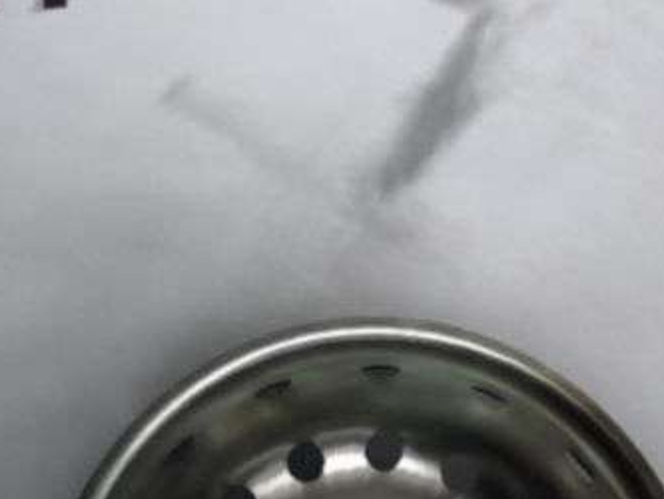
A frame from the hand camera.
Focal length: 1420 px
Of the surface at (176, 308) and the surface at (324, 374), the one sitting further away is the surface at (176, 308).
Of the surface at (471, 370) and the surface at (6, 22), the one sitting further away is the surface at (6, 22).
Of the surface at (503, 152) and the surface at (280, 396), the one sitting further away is the surface at (503, 152).
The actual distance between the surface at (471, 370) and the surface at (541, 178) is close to 6.0 cm.
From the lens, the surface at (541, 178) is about 23.6 cm away.
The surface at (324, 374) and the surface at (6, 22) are 9.3 cm apart.
